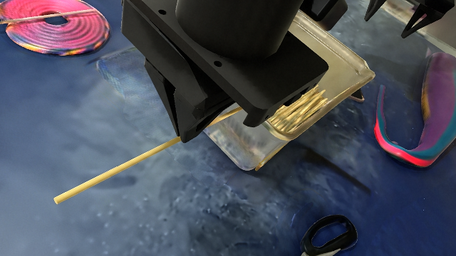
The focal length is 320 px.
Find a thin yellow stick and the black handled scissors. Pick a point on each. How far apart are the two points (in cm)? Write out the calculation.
Thin yellow stick: at (119, 168), depth ≈ 19.6 cm
Black handled scissors: at (342, 244), depth ≈ 37.7 cm
Offset across the image ≈ 23.2 cm
Depth offset = 37.7 − 19.6 = 18.1 cm
Total distance = √(offset across the image² + depth offset²) = √(23.2² + 18.1²) = 29.4 cm
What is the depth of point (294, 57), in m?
0.167
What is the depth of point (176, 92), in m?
0.166
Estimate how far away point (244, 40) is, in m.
0.141
